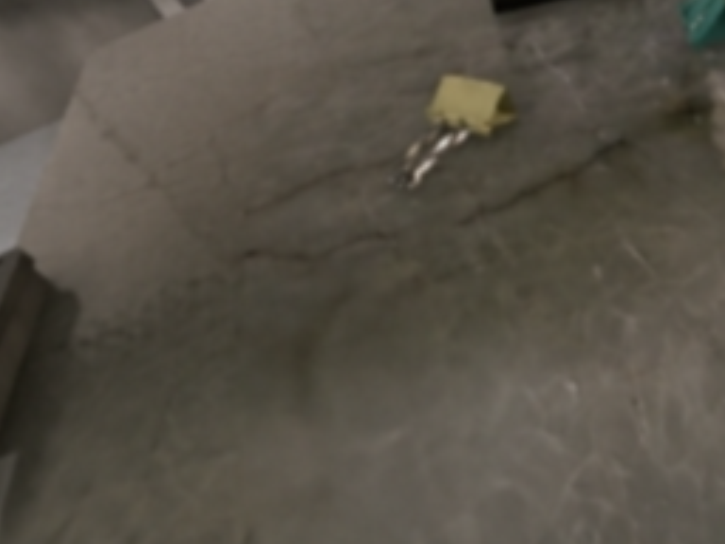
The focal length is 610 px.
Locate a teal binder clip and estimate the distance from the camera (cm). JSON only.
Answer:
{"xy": [712, 9], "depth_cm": 31.3}

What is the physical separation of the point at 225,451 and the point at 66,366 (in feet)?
0.449

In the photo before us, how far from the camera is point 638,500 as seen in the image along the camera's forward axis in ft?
0.559

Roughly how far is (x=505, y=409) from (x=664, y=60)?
23.6 cm

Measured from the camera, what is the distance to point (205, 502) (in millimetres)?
255

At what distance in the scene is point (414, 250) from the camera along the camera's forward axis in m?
0.307

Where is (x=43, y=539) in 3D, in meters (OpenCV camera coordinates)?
(-0.121, 0.112, 0.282)

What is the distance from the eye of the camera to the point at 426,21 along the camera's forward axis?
50.0cm

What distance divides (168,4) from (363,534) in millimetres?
1622

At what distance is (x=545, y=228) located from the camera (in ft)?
0.907

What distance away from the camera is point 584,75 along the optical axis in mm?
353

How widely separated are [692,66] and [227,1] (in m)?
0.555

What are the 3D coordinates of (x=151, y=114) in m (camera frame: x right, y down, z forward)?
(-0.157, -0.125, 0.588)

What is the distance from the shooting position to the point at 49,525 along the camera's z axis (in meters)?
0.286

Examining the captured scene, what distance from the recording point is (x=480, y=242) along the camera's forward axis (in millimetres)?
290

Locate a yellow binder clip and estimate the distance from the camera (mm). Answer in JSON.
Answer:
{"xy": [457, 97], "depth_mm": 364}
